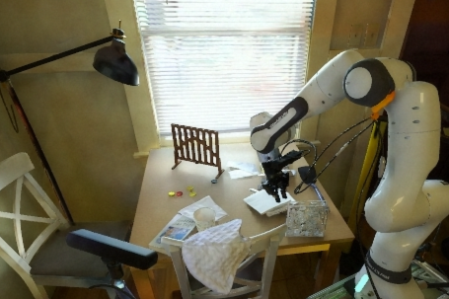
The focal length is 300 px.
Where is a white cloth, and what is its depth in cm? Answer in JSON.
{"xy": [216, 256], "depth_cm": 93.3}
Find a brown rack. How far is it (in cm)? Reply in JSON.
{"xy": [217, 139], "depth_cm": 146.1}
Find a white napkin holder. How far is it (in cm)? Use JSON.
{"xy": [308, 233], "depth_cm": 119.1}
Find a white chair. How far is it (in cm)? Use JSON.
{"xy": [250, 276], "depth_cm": 133.0}
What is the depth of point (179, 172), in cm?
160.1
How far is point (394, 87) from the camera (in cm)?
66.0
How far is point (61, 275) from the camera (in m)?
1.349
